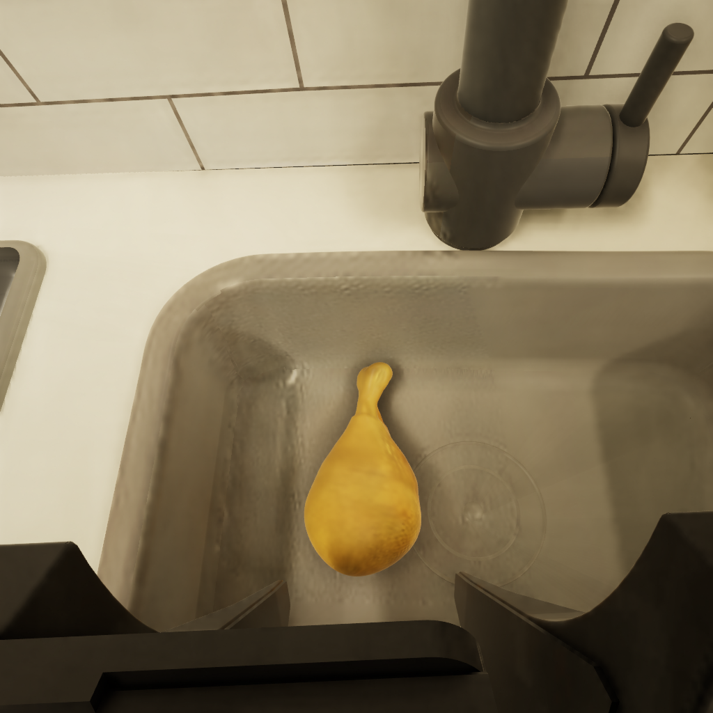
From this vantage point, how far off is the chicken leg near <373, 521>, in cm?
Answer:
Somewhere near 16.9cm.
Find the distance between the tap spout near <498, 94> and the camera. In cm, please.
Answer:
I'd estimate 12.6cm.
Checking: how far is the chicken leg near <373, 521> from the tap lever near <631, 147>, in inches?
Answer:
About 5.8in, straight-line.
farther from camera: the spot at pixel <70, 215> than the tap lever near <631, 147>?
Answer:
yes
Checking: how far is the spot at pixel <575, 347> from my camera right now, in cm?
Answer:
The camera is 21.1cm from the spot at pixel <575, 347>.
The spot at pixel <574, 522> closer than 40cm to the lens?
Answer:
yes
